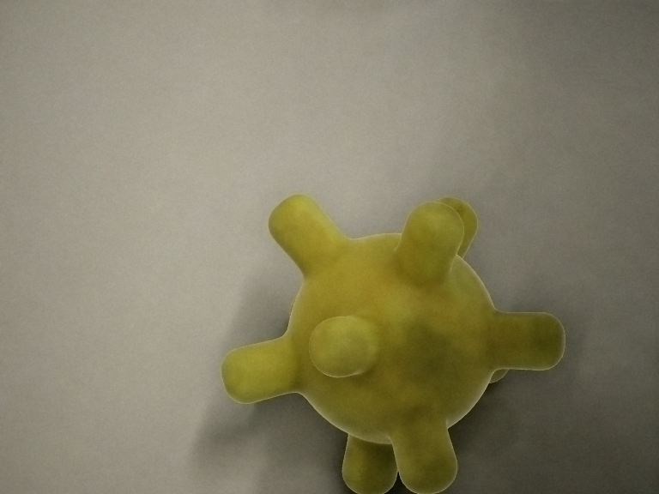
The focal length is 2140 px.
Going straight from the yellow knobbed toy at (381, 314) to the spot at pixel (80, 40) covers 13.6 cm.
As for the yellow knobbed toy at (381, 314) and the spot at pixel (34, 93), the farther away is the spot at pixel (34, 93).
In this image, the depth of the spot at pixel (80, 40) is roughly 55.8 cm.
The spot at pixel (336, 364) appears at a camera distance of 45.5 cm.
